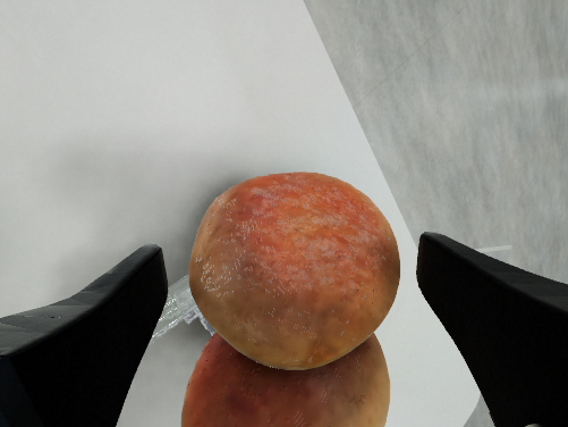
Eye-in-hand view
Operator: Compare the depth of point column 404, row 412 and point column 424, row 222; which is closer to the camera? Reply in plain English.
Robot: Point column 404, row 412 is in front.
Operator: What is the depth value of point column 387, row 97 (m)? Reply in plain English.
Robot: Depth: 1.2 m.
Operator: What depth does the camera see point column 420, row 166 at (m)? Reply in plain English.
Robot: 1.4 m, roughly.
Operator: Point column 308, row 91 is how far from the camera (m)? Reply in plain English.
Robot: Its depth is about 0.2 m.
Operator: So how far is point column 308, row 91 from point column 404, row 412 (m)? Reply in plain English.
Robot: It comes to 0.3 m.
